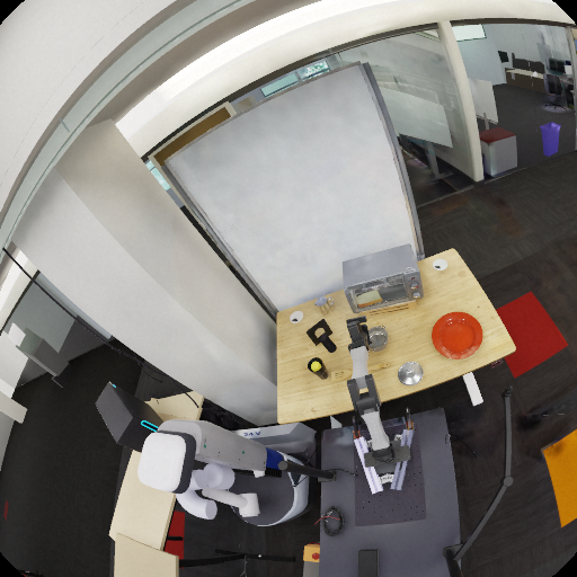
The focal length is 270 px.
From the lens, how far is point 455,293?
4.048ft

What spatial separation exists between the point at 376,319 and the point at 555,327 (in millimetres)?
1664

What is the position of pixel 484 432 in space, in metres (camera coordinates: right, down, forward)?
(1.318, 0.968, 1.296)

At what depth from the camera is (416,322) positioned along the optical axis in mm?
1252

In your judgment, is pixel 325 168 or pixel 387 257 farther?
pixel 387 257

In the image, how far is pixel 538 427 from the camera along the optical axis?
1.074 metres

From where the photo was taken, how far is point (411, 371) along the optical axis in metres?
1.105

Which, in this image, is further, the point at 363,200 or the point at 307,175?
the point at 363,200

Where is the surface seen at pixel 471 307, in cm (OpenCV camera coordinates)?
(92.3, 9.4, 114.0)

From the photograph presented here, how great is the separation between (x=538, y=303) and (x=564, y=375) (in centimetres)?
67.9

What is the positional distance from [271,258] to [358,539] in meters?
1.503

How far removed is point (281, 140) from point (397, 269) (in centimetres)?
81.0

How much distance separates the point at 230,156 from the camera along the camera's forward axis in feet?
3.698

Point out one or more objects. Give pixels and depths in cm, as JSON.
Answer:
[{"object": "wooden slotted stand", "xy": [393, 307], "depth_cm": 131.7}, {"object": "silver pot lid", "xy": [406, 374], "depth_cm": 110.3}, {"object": "grey toaster oven", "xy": [385, 284], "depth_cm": 118.3}, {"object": "red plate", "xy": [455, 331], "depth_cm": 110.8}, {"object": "black metal bookend", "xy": [323, 338], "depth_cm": 146.0}]

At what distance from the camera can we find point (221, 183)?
1.214 meters

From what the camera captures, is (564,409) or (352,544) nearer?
(352,544)

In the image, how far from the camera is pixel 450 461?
828 mm

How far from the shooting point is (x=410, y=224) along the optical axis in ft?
4.558
